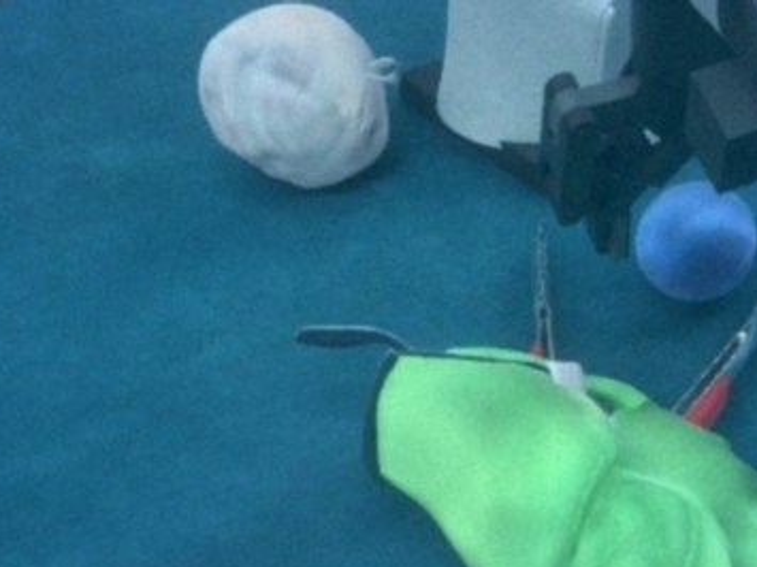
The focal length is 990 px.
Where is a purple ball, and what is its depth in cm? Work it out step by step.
Location: (689, 220)
Opposite edges: (652, 284), (738, 198)
Size in pixels = √((738 - 652)² + (284 - 198)²) = 122 px
Actual size ≈ 5.9 cm
Distance from the camera = focal length × actual size / size in pixels = 990 × 5.9 / 122 = 47.9 cm
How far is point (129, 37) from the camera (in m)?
0.810
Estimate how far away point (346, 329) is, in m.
0.448
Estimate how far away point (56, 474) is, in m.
0.461
